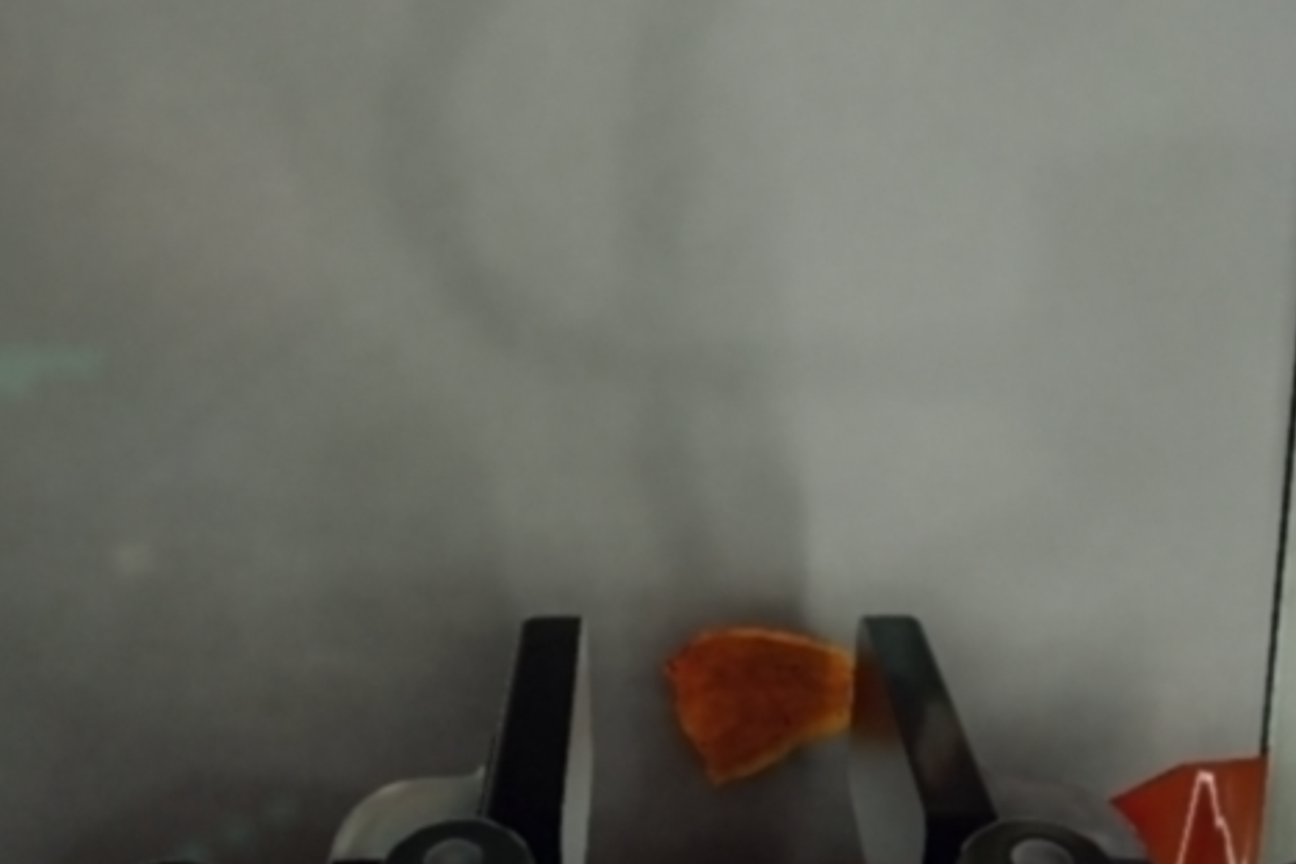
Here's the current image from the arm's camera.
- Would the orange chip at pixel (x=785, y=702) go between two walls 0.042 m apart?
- yes
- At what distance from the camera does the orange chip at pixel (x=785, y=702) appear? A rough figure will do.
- approximately 0.16 m
